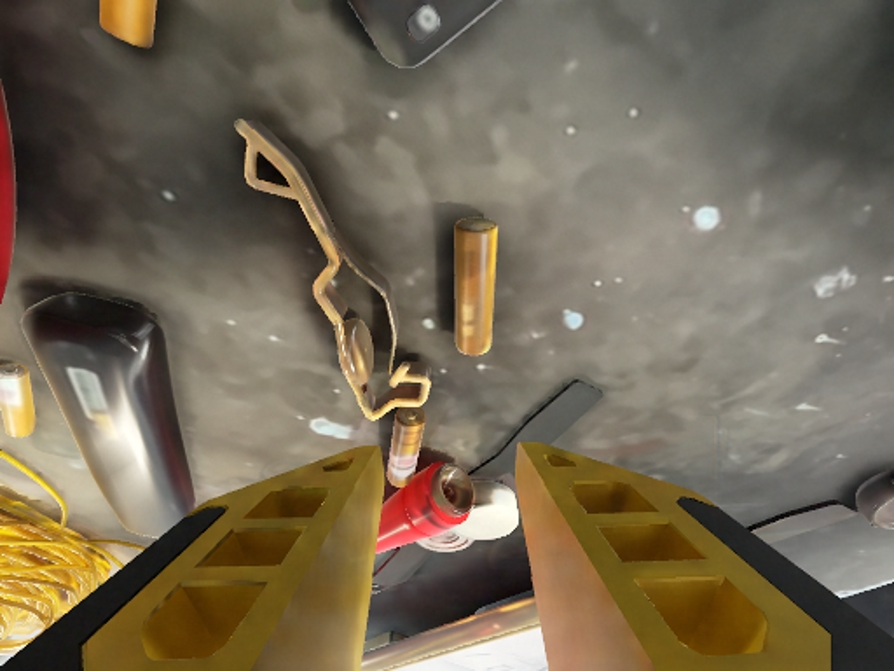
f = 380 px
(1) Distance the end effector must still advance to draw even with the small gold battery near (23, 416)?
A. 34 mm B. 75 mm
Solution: B
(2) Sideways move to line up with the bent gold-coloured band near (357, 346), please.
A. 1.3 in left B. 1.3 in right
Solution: A
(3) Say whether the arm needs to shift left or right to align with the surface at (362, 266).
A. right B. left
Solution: B
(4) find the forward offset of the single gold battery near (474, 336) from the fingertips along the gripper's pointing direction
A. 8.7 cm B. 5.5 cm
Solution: B
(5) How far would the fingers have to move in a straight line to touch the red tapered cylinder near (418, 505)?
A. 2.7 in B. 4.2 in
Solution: B
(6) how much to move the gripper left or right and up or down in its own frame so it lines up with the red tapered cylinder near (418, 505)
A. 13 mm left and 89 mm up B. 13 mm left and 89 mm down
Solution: B
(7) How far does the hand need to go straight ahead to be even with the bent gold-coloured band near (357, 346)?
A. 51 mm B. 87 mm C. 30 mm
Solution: A
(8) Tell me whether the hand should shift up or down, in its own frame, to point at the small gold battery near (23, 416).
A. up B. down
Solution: B
